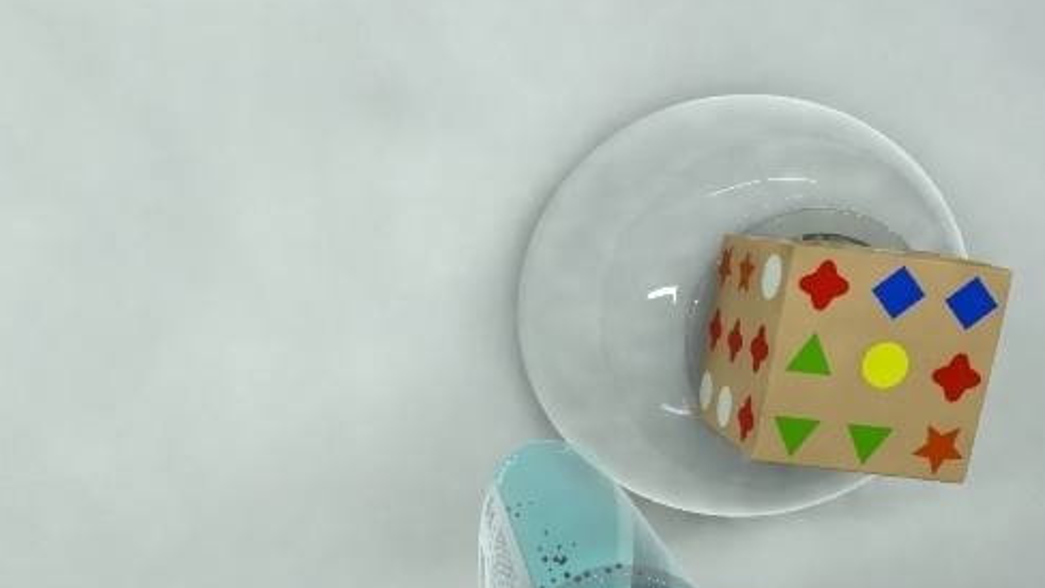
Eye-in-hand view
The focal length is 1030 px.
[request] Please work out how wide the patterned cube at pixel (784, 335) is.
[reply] Probably around 7.1 centimetres.
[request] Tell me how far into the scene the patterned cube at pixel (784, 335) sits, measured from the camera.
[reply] The camera is 24.4 centimetres from the patterned cube at pixel (784, 335).
